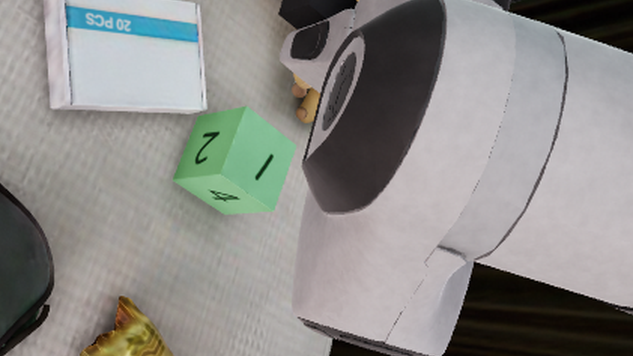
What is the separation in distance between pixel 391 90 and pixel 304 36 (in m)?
0.188

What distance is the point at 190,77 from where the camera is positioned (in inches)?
25.53

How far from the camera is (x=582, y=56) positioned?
27.6 centimetres

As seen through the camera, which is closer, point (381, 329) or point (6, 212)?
point (381, 329)

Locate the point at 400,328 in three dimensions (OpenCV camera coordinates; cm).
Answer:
(3.5, 6.3, 32.4)

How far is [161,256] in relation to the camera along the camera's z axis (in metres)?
0.646

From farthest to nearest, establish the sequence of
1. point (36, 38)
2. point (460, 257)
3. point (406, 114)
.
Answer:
point (36, 38) → point (460, 257) → point (406, 114)

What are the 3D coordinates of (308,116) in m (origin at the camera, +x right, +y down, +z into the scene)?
(-0.008, -0.061, 0.768)

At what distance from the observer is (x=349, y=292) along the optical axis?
0.322 metres

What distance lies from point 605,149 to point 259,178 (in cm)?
40.7

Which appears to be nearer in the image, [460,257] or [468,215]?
[468,215]

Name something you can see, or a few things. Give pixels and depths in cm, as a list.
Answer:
- green cube [238, 153]: 62.8 cm
- gold snack package [122, 352]: 57.4 cm
- white box [154, 69]: 62.2 cm

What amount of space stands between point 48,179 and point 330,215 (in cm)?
32.4

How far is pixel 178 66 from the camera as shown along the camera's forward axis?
640 mm

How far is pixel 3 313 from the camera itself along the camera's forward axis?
1.693 ft

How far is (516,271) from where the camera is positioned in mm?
297

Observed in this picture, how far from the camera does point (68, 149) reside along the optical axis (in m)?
0.590

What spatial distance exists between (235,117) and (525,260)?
0.392 meters
